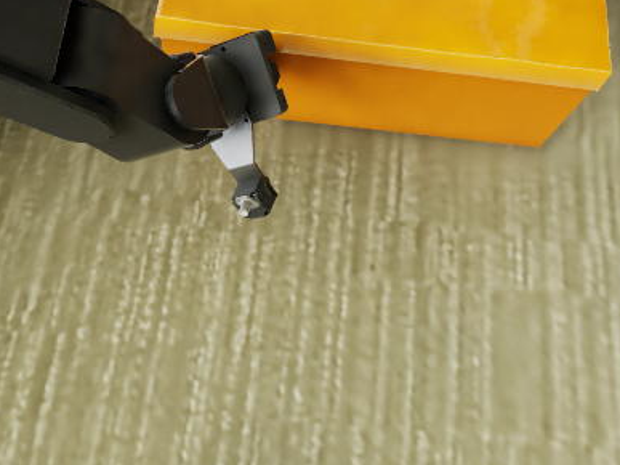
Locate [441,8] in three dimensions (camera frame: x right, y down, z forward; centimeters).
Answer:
(11.6, -19.8, 60.2)

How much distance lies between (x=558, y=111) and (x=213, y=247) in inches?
14.38

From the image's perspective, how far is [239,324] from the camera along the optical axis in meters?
0.668

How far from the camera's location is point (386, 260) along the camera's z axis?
0.699m

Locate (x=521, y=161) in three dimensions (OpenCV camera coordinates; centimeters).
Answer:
(23.1, -7.8, 74.7)

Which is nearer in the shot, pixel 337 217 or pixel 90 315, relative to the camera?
pixel 90 315

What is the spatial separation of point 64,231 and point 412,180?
348mm

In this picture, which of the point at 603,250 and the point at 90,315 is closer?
the point at 90,315

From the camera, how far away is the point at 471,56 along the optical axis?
0.593 m

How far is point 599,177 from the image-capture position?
2.457 feet

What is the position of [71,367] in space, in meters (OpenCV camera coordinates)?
(-0.211, 0.119, 0.645)

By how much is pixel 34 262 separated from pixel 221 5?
29.6 centimetres

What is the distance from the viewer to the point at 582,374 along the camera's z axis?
68.0 cm

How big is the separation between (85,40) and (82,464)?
14.77 inches

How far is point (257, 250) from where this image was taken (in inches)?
27.23

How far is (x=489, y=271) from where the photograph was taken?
70.4cm

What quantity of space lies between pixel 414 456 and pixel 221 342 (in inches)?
8.02

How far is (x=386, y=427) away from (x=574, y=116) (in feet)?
1.322

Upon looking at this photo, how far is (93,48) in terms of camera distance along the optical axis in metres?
0.418

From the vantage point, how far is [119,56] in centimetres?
42.8
